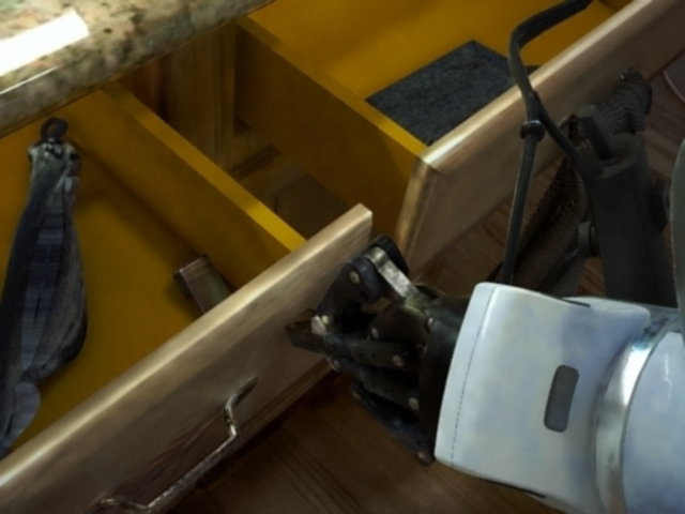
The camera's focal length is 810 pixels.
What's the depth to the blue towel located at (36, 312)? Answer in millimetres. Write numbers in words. Four hundred seventy-three millimetres
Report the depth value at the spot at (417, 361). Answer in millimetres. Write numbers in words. Three hundred seventy-nine millimetres
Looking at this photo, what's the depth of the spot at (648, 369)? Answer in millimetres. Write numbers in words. Two hundred seventy-one millimetres
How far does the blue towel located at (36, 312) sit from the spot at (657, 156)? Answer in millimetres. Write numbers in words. One thousand six hundred forty-three millimetres
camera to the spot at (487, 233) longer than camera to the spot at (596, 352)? Yep
